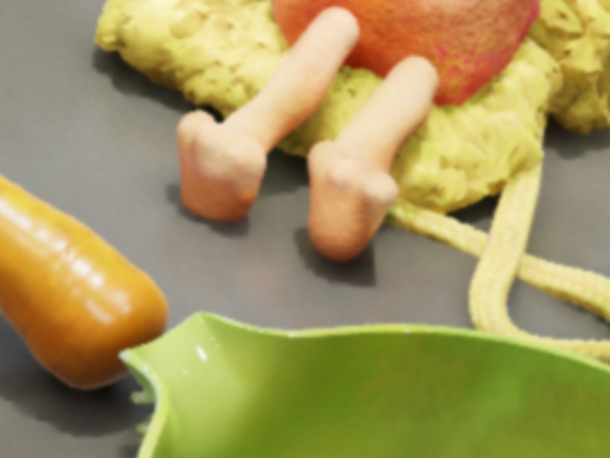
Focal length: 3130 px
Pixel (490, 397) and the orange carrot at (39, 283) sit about 5.6 inches from each other.
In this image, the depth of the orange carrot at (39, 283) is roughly 34.9 inches.
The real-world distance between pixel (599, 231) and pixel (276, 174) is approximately 4.4 inches.
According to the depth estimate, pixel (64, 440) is 34.9 inches from the camera.
